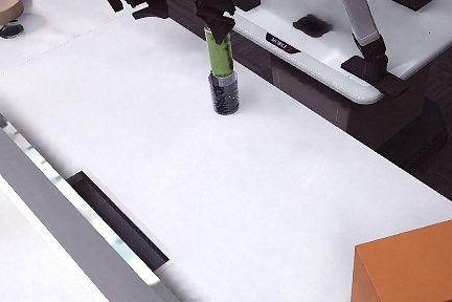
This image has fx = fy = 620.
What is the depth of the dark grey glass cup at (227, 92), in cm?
162.5
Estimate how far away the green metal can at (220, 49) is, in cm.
151.0
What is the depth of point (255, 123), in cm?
162.3
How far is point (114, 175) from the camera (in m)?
1.516
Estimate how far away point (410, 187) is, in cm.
144.0
